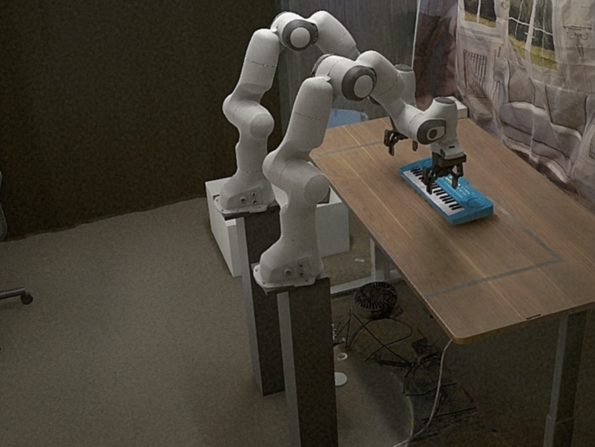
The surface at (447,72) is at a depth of 3.84 metres.
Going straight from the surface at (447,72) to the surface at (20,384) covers 2.29 metres.
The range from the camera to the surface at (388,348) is 3.61 metres.
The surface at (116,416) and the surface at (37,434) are 0.31 metres apart.
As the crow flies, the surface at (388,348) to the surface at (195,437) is 0.86 metres.
